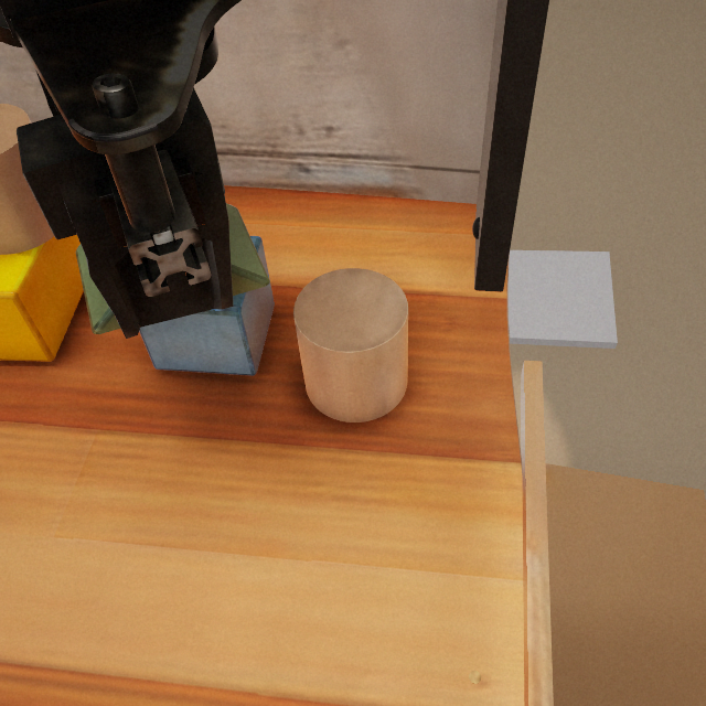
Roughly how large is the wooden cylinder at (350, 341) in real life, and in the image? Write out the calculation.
Actual span ≈ 4.1 cm
Opposite edges: (350, 268), (350, 422)
Span in pixels = 422 − 268 = 154 px
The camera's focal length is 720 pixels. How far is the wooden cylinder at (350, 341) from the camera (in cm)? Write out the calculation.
Distance from the camera = focal length × actual span / span in pixels = 720 × 4.1 / 154 = 19.2 cm
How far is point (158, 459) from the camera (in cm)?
19.1
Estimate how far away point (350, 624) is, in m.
0.16
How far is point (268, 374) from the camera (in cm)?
20.7
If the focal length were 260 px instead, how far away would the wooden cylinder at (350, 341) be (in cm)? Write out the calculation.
Distance from the camera = focal length × actual span / span in pixels = 260 × 4.1 / 154 = 6.9 cm
